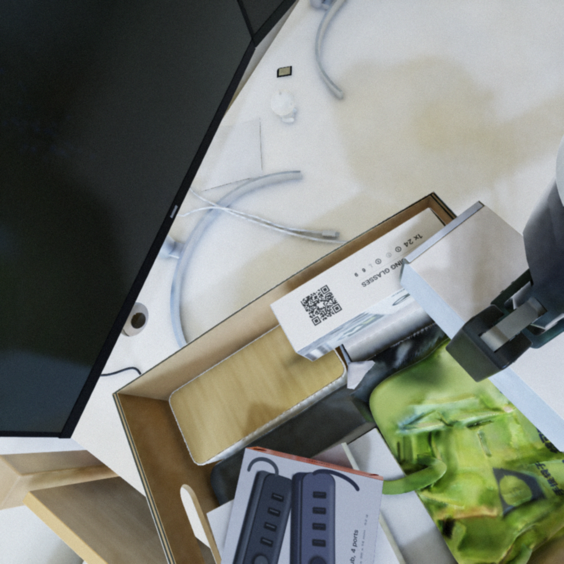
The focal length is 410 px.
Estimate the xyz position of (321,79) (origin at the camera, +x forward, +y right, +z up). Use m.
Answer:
(0.837, 0.081, 0.415)

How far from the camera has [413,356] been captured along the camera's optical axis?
0.481m

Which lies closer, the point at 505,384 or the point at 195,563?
the point at 505,384

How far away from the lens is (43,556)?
974 mm

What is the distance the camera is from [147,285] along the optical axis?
0.768 meters

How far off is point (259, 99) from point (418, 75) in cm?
31.8

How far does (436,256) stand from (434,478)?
0.773 feet

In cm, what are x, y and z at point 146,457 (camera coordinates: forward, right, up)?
(40.2, -13.4, -17.3)

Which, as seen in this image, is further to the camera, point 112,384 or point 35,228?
point 112,384

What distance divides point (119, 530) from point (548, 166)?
0.908 meters

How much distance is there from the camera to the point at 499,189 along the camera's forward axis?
67.0 centimetres

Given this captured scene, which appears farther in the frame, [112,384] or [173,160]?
[112,384]

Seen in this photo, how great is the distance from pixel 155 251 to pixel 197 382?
181mm

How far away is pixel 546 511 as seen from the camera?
34.8 centimetres

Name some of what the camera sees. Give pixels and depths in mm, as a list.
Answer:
- wood-grain slab (211,429): 473 mm
- cable (323,232): 709 mm

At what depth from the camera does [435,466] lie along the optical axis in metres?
0.410

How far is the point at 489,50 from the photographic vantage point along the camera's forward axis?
76.5 cm

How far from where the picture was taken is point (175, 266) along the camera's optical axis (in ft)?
2.434
